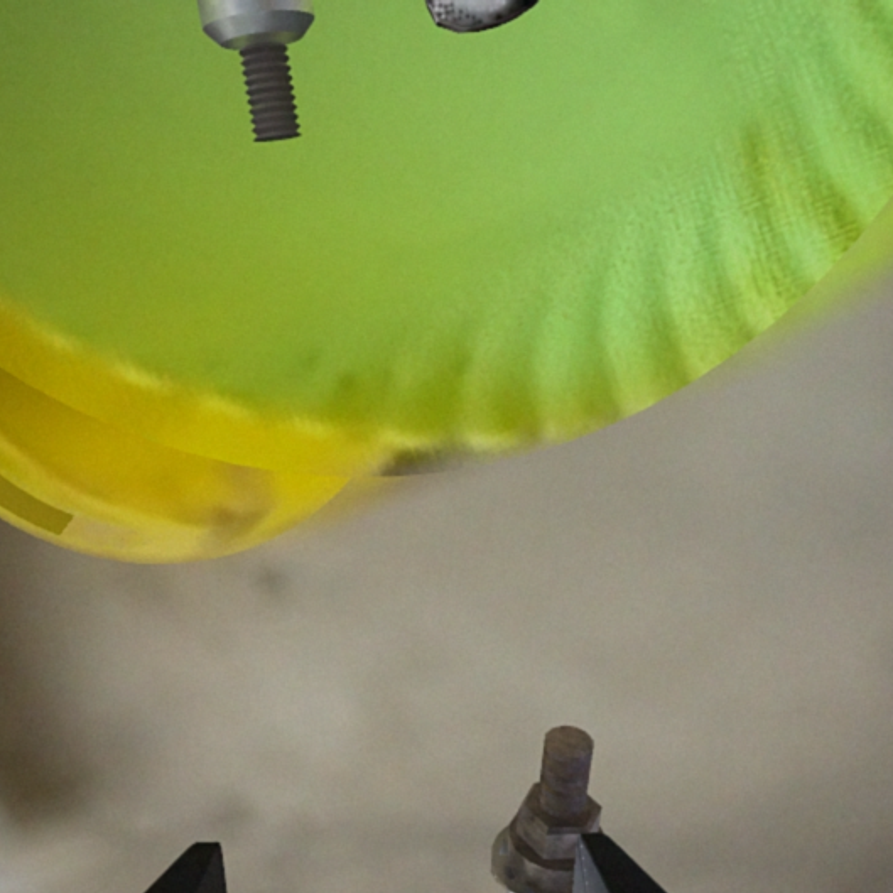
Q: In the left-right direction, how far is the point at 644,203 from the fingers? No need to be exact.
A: Lining my fingers up with the point at 644,203 takes a sideways move of 4 cm right.
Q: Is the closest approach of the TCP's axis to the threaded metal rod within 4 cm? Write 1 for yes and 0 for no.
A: 0
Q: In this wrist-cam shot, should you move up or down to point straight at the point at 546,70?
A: In the wrist camera image, pointing straight at the point at 546,70 requires the gripper to move up.
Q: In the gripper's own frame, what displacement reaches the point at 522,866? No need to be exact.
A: In the end effector's own frame, reaching the point at 522,866 takes a move of 2 cm right, 5 cm down and 6 cm forward.
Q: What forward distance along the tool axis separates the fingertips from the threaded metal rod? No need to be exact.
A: The gripper's remaining advance to be level with the threaded metal rod is 6 cm.
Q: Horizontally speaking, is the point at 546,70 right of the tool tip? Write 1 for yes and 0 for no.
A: 1
